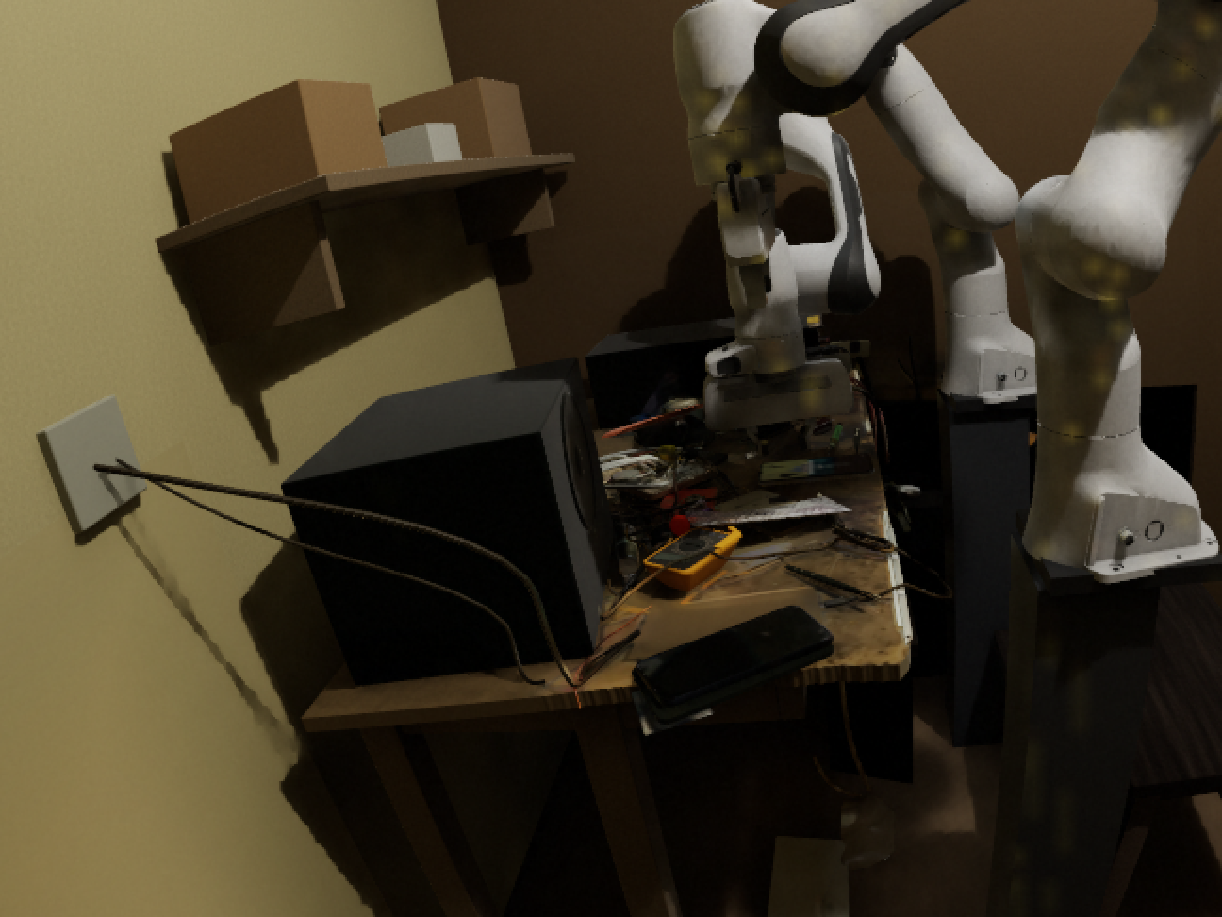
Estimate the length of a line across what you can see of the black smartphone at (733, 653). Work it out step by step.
True size ≈ 17.6 cm
Edge pixels: (647, 686), (818, 622)
Size in the image = √((818 - 647)² + (686 - 622)²) = 183 px
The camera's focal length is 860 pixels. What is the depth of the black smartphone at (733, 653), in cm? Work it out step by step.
Depth = focal length × true size / size in the image = 860 × 17.6 / 183 = 82.7 cm
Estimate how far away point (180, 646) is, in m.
0.793
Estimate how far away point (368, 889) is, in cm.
108.5
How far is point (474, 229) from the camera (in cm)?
156.5
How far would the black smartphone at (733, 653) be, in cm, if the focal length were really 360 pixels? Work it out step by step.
Depth = focal length × true size / size in the image = 360 × 17.6 / 183 = 34.6 cm
